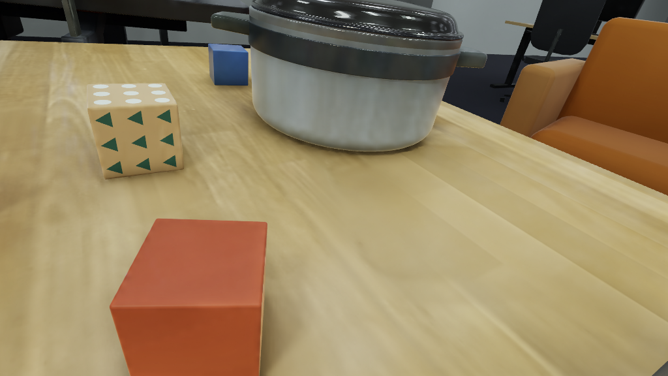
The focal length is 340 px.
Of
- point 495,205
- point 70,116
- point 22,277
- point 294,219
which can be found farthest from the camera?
point 70,116

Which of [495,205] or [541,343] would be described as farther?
[495,205]

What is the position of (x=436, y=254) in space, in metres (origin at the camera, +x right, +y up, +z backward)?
(0.036, -0.024, -0.120)

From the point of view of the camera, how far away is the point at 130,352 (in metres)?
0.064

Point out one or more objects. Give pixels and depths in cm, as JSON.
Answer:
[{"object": "red block", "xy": [174, 282], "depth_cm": 6.3}, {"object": "blue cube", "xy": [233, 66], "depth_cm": 25.5}, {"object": "small puzzle cube", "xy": [124, 125], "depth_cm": 12.6}]

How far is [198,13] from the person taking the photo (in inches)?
14.63

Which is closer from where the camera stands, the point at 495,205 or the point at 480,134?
the point at 495,205

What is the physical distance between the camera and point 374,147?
0.593ft

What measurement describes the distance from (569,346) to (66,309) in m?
0.132

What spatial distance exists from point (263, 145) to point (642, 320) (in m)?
0.165

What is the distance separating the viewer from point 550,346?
3.67 inches

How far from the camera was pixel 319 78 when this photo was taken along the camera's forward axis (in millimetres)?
161

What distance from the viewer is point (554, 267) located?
12.3 cm

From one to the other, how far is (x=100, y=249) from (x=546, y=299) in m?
0.139

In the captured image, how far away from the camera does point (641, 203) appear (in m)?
0.179

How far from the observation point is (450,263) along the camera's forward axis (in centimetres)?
11.8

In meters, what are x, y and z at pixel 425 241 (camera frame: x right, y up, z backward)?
(0.034, -0.020, -0.126)

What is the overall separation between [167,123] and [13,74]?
17.3cm
